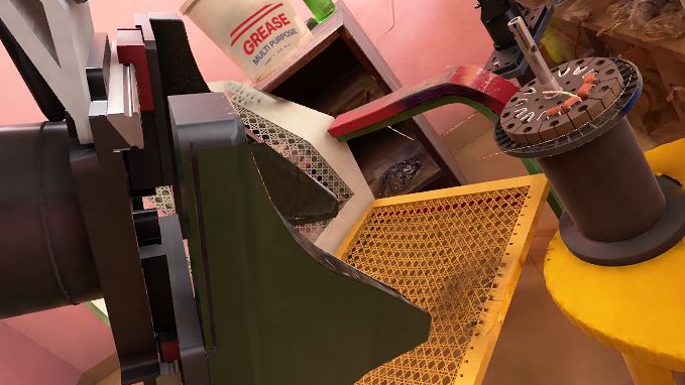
1. What is the depth value of the brown motor stator @ column 594, row 90, in inches?
18.0 inches from the camera.
2. Let me check the distance from the armchair @ column 363, row 208 to the spot at column 140, row 377. Give it in inches.
roughly 33.5 inches
3. Can you tell how far the armchair @ column 363, row 208 is from the camera, in inches?
Its depth is about 38.5 inches.
